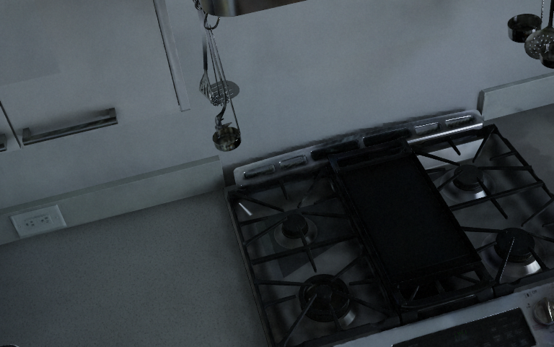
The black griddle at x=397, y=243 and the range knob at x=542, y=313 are 0.34 m apart.
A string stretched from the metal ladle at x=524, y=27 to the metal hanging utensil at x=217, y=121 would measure 0.76 m.
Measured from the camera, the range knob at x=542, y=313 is 1.41 m away.
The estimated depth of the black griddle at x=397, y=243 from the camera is 1.55 m.
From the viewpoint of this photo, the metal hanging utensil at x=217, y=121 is 1.40 m away.
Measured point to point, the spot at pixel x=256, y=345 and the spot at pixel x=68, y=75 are 0.70 m apart.
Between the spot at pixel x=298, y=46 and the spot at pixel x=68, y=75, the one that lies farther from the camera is the spot at pixel x=298, y=46.
